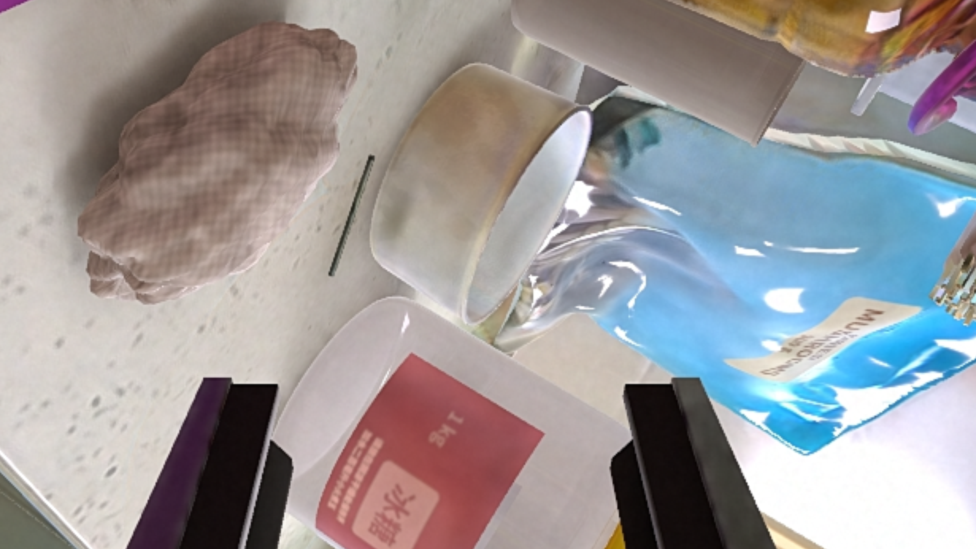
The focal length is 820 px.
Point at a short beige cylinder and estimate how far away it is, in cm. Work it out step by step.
Pixel: (480, 137)
Edges: (422, 293), (528, 81)
Apparent size = √((528 − 422)² + (293 − 81)²) = 237 px
True size ≈ 11.0 cm
Distance = focal length × true size / apparent size = 820 × 11.0 / 237 = 38.1 cm
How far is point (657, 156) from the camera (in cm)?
44.2
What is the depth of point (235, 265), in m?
0.23
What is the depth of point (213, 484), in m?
0.11
